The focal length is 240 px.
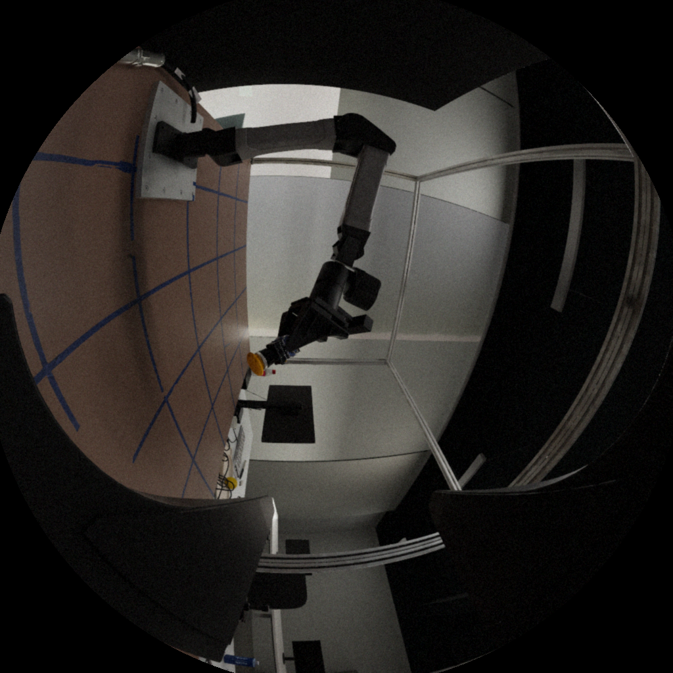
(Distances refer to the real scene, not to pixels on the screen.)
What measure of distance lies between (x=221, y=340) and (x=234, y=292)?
277 mm

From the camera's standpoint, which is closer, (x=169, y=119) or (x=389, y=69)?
(x=169, y=119)

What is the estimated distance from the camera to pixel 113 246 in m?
0.25

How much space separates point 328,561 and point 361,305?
74.0 cm

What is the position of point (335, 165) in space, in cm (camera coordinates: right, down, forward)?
(-0.5, -88.4, 104.2)

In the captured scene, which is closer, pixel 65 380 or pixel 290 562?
pixel 65 380

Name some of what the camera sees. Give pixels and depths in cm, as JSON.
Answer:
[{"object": "yellow button", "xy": [275, 355], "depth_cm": 35.5}]

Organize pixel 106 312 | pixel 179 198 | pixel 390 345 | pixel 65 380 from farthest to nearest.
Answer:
1. pixel 390 345
2. pixel 179 198
3. pixel 106 312
4. pixel 65 380

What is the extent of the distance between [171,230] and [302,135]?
0.35 meters

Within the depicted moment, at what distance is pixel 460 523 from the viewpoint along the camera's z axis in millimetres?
61

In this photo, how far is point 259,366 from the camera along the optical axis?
0.33m

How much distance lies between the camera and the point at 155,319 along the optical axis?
0.41 meters

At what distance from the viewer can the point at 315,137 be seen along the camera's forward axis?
1.165ft

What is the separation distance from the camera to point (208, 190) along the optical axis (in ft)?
1.92

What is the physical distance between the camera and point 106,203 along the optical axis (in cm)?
20.5

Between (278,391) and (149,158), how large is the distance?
145.3 cm

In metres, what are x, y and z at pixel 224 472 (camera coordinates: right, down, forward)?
(-0.568, 0.691, 1.003)

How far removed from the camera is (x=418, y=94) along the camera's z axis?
0.77m
